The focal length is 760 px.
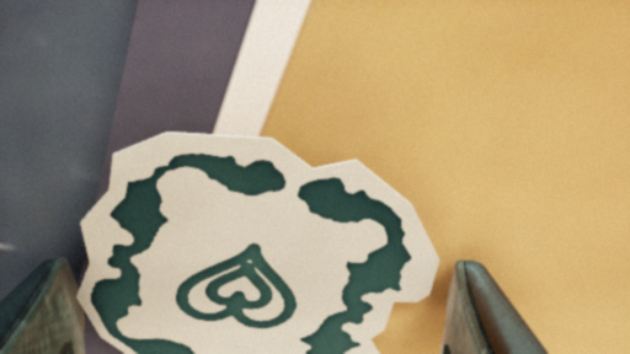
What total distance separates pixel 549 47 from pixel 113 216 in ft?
0.202

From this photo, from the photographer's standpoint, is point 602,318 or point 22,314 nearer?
point 22,314

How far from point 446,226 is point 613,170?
24 mm

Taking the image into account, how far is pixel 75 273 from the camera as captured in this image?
121 mm

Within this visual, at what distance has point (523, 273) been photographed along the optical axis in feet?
0.386

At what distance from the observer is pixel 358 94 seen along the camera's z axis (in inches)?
3.69

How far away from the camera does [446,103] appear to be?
0.311 feet

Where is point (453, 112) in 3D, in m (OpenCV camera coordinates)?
(0.017, -0.008, 0.096)

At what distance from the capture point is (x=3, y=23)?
90 mm

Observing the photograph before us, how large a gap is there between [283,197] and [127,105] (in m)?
0.024

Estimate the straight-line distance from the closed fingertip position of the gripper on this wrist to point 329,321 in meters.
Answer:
0.014

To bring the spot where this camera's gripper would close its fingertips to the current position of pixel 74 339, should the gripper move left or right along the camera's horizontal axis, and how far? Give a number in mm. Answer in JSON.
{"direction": "left", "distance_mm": 27}

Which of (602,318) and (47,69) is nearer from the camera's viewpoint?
(47,69)

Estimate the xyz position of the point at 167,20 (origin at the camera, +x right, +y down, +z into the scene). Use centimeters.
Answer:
(-1.7, -1.8, 8.6)

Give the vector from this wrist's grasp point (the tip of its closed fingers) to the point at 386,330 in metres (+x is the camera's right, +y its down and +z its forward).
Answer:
(0.021, 0.008, 0.011)

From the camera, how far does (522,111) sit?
0.096 metres

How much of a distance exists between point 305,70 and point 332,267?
0.113 ft

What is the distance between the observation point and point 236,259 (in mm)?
112

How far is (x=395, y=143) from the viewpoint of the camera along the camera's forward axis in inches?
3.91

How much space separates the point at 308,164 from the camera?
4.00 inches

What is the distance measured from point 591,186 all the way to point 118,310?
0.241 feet

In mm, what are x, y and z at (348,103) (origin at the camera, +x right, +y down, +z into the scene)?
(4, -9, 95)

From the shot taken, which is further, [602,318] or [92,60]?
[602,318]

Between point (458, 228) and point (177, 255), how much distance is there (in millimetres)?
41
